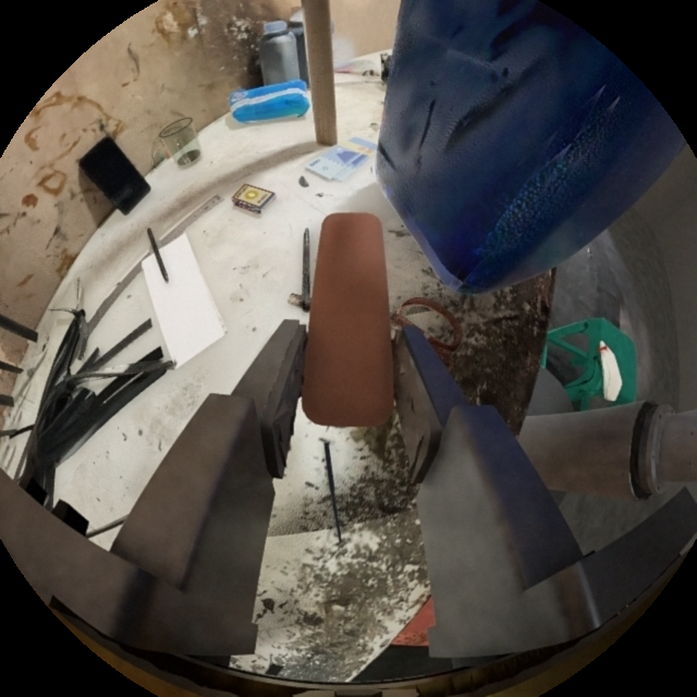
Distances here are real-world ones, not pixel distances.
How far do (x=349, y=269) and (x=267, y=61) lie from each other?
0.71m

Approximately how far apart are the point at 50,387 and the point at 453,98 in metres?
0.58

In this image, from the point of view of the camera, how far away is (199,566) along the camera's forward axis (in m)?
0.02

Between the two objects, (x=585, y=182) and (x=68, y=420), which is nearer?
(x=585, y=182)

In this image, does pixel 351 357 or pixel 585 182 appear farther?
pixel 585 182

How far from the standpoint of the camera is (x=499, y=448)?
29 millimetres

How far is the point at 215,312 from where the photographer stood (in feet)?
0.94

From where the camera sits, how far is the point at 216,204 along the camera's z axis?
337 millimetres

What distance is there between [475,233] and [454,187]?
44 millimetres

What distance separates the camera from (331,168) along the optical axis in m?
0.36

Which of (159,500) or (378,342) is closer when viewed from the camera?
(159,500)

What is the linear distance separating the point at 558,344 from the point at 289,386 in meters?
1.26

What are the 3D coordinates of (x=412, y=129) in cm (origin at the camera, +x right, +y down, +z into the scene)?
(6.2, -21.2, 20.0)

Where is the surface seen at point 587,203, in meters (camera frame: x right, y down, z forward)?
(0.173, -0.105, 0.124)

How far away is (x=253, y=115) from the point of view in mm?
393

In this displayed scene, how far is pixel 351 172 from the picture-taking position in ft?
1.18

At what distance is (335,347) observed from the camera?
6.9 centimetres
